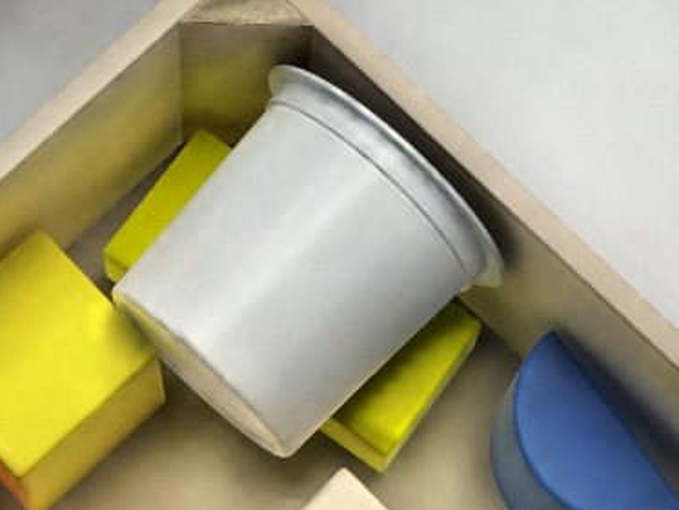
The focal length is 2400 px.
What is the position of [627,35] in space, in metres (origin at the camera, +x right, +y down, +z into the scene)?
(0.053, -0.040, 0.441)

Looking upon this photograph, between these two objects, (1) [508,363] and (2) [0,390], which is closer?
(2) [0,390]

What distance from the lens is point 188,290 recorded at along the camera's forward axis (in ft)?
1.197

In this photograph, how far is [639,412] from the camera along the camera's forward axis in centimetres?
39.1

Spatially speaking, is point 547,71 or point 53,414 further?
point 547,71

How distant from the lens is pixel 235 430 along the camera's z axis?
0.414 m

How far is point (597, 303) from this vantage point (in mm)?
366

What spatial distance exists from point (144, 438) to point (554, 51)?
4.07 inches

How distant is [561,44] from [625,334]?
0.290 feet

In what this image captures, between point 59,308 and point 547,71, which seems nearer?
point 59,308

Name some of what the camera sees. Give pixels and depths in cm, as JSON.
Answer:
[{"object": "yellow block", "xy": [53, 365], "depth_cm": 38.5}, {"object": "white tapered cylinder", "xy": [326, 252], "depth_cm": 36.4}, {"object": "blue block", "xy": [565, 438], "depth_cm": 38.6}]

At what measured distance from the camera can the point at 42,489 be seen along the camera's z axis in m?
0.395

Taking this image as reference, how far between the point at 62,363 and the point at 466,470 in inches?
2.93

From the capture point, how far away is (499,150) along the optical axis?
43.3 centimetres

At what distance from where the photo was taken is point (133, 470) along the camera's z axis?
411 mm

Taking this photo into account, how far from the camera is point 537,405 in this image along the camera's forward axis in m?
0.388

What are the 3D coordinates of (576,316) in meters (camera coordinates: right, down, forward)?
(0.037, 0.010, 0.379)
